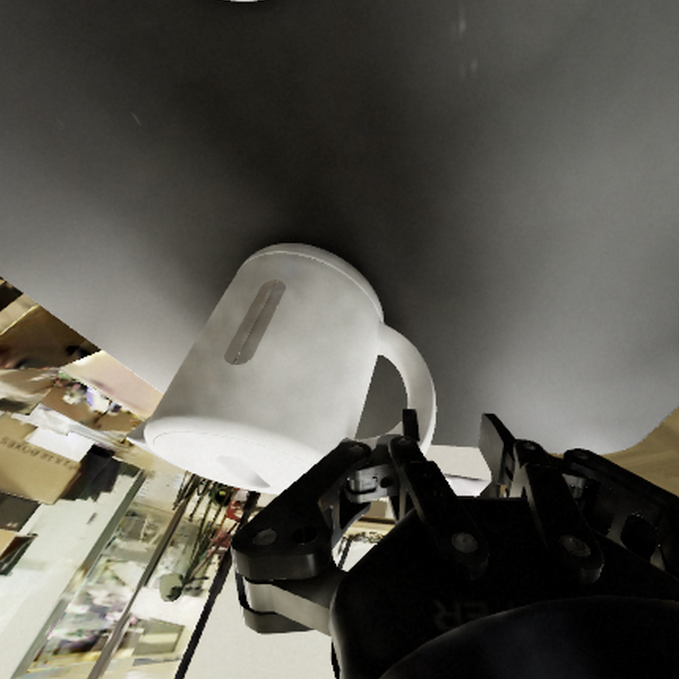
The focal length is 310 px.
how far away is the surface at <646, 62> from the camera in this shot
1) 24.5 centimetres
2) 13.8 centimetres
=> 2) 13.8 centimetres
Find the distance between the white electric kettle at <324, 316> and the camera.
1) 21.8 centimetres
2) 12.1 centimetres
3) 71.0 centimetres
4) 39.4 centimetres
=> 1) 21.8 centimetres
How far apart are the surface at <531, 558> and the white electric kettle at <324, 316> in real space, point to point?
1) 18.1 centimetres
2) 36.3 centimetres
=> 1) 18.1 centimetres
